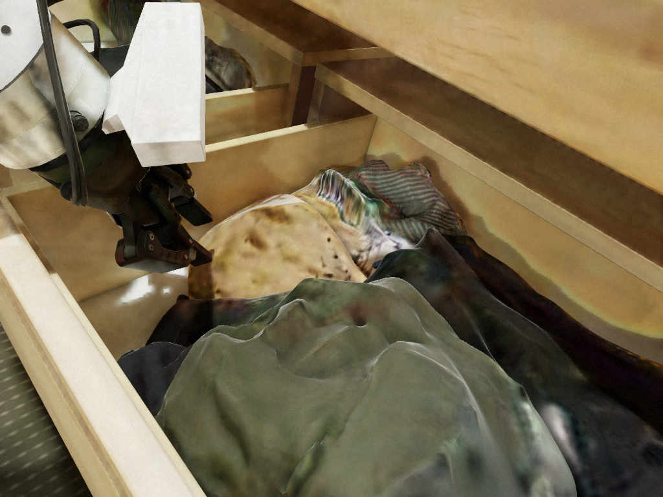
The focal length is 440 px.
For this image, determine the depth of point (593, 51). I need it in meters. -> 0.30
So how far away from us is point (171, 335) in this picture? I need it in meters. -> 0.41
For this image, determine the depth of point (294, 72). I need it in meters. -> 0.61
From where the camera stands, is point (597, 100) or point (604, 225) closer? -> point (597, 100)
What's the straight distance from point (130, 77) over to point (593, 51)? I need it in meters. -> 0.31
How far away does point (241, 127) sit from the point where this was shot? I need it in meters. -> 0.63
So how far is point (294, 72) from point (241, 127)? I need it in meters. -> 0.11
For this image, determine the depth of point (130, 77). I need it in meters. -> 0.27
